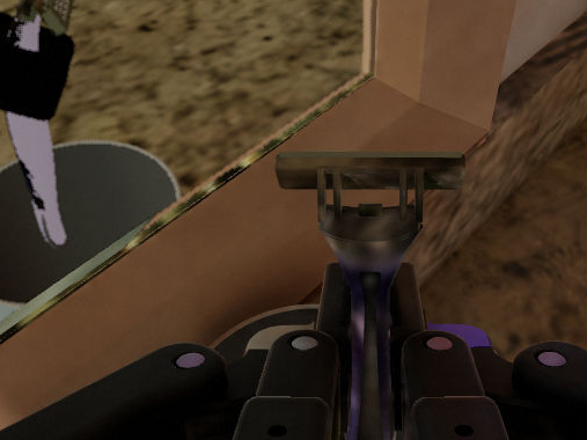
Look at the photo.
Looking at this photo, what's the depth of pixel (412, 423) (inches)? Return JSON.
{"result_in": 3.7}

So which is further, pixel (233, 344) or pixel (413, 286)? Return JSON.
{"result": "pixel (233, 344)"}

How much further away from here is pixel (294, 162) than pixel (166, 423) (inches)? Return JSON.
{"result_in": 1.0}

Quick sanity check: pixel (419, 159) more than 3.4 inches out from the camera? Return JSON.
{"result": true}

What's the distance to pixel (64, 118) from the camera position (inches)? Return JSON.
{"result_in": 6.1}

Based on this photo, what's the distance between pixel (233, 344) and pixel (413, 286) (inches)? Return JSON.
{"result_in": 3.5}

